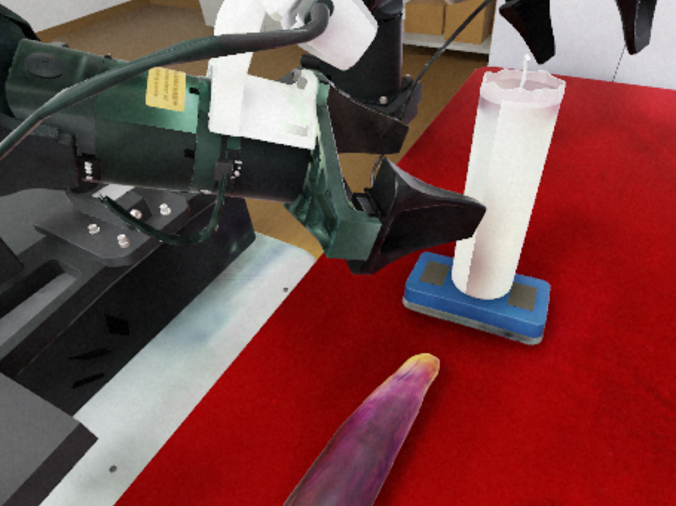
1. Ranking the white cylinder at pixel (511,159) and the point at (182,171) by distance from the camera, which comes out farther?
The white cylinder at pixel (511,159), by depth.
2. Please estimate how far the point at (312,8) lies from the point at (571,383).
Close to 310 millimeters.
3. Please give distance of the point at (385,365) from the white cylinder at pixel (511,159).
178 millimeters or so.
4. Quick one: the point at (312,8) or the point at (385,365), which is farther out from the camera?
The point at (385,365) is further.
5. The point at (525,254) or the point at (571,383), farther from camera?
Looks like the point at (525,254).
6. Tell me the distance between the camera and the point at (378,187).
The camera is 197 millimeters from the point at (378,187).
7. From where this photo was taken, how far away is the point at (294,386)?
I'd say 336 millimeters.
